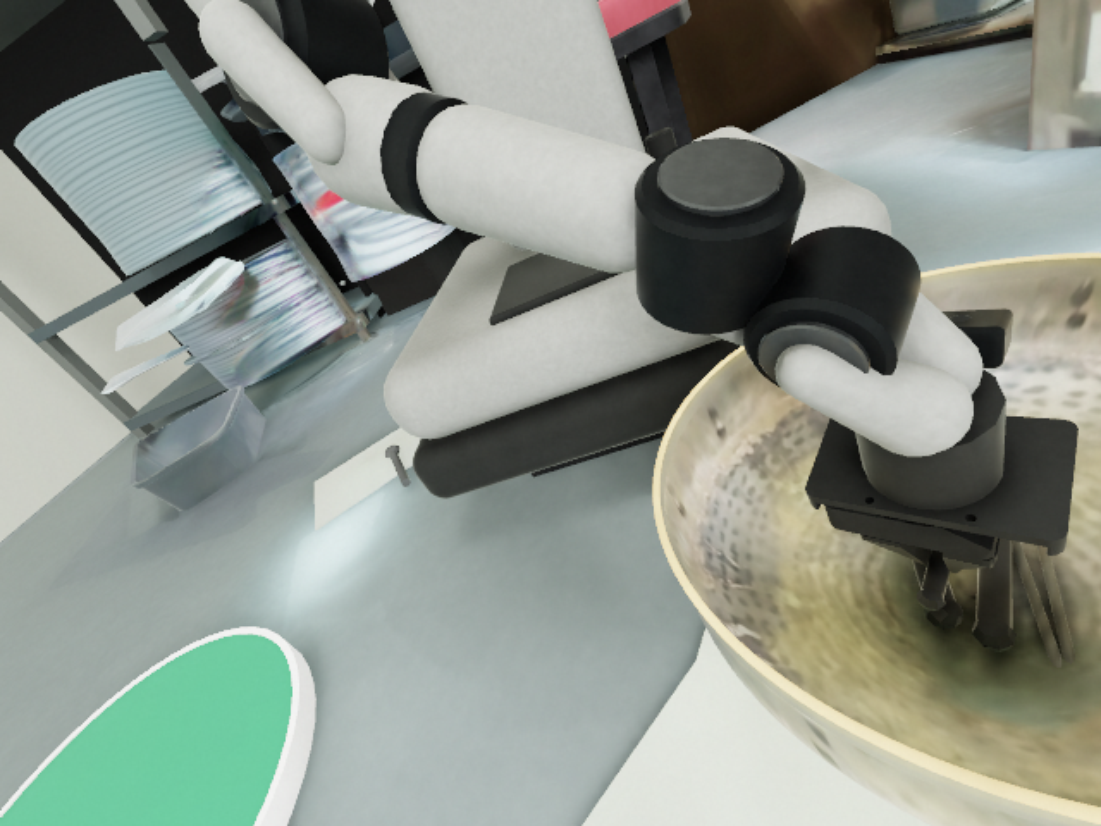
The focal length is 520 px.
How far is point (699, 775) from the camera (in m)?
0.317
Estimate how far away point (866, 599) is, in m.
0.340
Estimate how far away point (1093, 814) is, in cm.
14.3
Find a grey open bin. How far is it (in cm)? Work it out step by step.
Location: (224, 446)
Edge pixels: (144, 488), (259, 411)
Size in the image = sqrt((259 - 144)**2 + (488 - 411)**2) = 138 px
Physical size ~ 29.7 cm
Depth = focal length * physical size / size in the image = 520 * 29.7 / 138 = 111.9 cm
